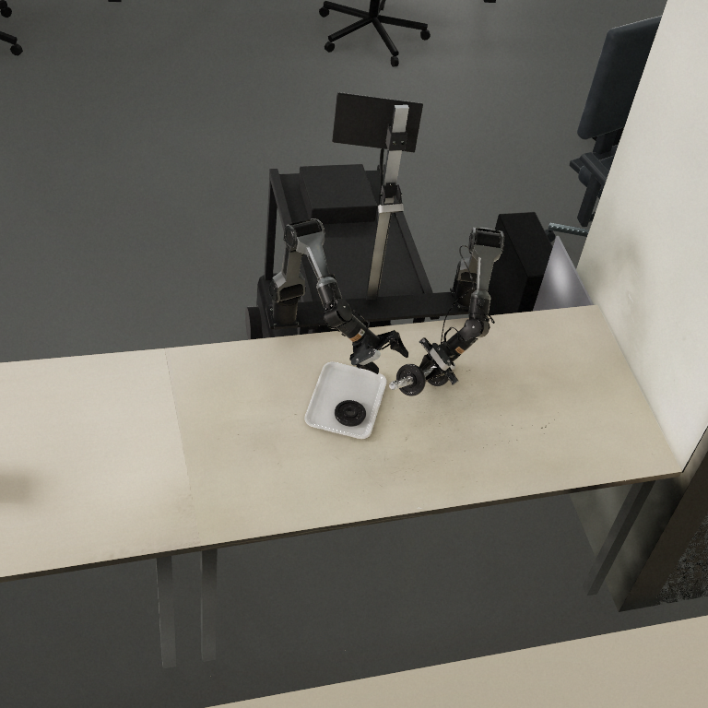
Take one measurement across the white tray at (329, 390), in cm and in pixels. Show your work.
True size ≈ 20.0 cm
Opposite edges: (314, 390), (378, 410)
Size in pixels = √((378 − 314)² + (410 − 390)²) = 67 px
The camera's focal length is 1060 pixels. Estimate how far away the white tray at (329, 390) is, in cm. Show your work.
Distance = focal length × true size / size in pixels = 1060 × 20.0 / 67 = 316.4 cm
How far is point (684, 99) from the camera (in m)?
2.955
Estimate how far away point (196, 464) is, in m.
2.911
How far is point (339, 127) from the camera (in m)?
2.995
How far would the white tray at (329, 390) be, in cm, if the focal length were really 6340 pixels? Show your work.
Distance = focal length × true size / size in pixels = 6340 × 20.0 / 67 = 1892.5 cm
